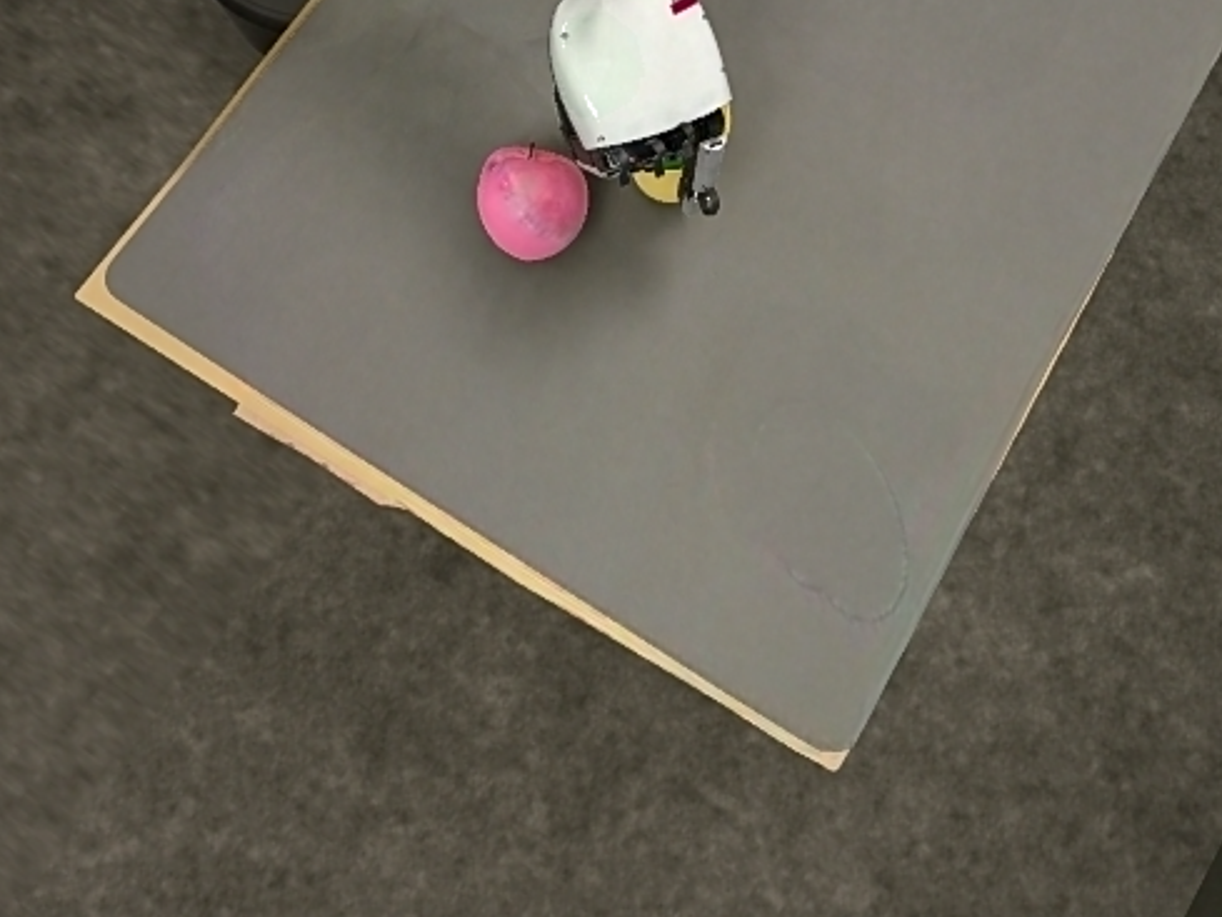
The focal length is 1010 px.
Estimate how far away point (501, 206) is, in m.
0.673
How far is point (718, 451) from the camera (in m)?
0.710
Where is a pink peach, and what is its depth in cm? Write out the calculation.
Position in the image: (511, 203)
Edge pixels: (477, 201), (586, 201)
Span in pixels = 586 − 477 = 109 px
True span ≈ 7.3 cm
Depth = focal length × true span / span in pixels = 1010 × 7.3 / 109 = 67.6 cm
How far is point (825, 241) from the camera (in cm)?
74.4
